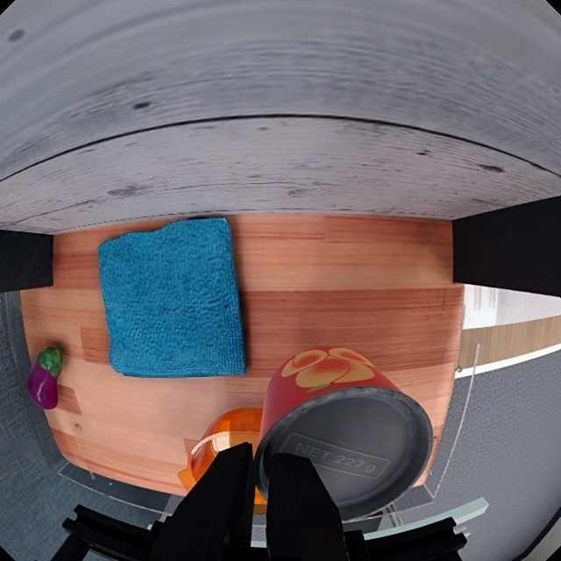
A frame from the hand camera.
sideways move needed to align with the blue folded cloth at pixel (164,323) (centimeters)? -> 7.2 centimeters left
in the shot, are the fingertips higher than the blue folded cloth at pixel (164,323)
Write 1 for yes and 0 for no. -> 0
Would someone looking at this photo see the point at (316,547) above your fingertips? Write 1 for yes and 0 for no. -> 0
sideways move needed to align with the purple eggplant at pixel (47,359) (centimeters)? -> 19.0 centimeters left
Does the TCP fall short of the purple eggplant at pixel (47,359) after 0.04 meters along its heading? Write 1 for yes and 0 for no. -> 1
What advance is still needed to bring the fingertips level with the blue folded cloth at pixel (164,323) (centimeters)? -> 9.0 centimeters
